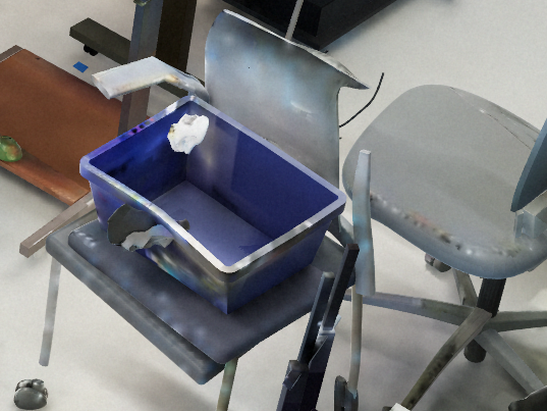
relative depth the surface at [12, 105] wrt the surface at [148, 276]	1.09 m
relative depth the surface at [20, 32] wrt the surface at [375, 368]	0.84 m
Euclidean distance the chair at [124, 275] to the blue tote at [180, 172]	0.34 m
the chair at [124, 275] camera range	4.04 m
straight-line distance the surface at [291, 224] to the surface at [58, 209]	0.99 m
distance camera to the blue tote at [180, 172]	4.28 m
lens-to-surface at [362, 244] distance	4.13 m
